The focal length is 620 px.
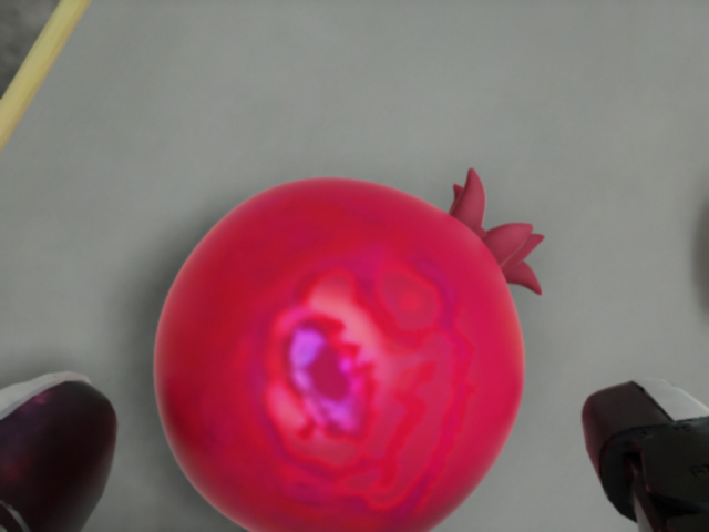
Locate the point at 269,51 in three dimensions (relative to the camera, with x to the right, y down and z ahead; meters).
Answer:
(-0.023, -0.059, 0.170)

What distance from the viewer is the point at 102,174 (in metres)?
0.161

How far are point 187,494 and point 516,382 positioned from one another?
0.096 m

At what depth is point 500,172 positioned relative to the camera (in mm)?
181

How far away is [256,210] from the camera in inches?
4.58

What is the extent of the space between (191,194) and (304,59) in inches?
1.91

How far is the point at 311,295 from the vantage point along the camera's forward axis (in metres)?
0.100

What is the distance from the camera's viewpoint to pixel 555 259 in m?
0.183

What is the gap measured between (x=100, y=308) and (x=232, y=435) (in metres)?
0.076

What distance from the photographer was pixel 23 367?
6.15 inches

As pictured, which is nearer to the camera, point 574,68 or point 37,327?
point 37,327

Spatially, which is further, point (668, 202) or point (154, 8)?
point (668, 202)

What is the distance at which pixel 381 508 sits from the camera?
10.3 centimetres

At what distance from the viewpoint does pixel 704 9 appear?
195 millimetres

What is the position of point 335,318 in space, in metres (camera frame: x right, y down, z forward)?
(-0.003, 0.008, 0.099)

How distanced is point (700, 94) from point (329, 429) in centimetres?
16.7
